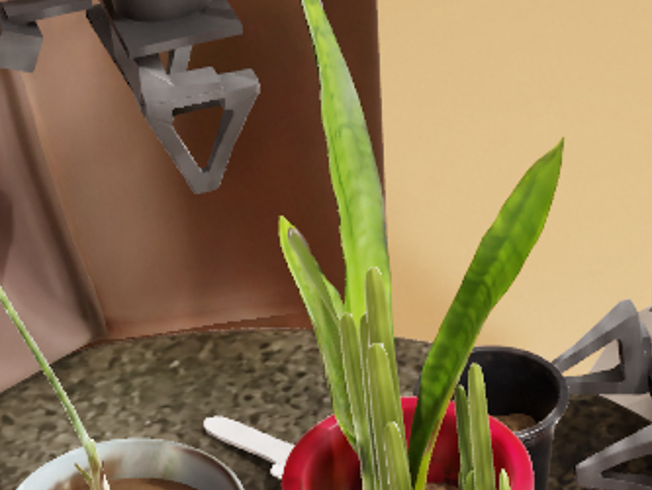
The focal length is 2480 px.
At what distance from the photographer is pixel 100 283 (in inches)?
67.50

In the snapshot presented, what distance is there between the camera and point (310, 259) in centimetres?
126.6

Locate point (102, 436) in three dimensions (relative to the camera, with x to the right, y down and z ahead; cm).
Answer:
(-15.0, 12.8, 166.4)

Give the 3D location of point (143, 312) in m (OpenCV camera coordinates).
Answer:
(-0.128, 0.047, 1.735)

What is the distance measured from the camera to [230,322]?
1775 millimetres

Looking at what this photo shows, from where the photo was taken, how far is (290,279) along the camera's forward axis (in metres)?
1.743

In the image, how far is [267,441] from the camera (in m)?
1.634

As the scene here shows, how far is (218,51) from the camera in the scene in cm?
162.8

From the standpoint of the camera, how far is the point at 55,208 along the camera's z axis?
5.462ft

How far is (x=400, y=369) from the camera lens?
1.708 m
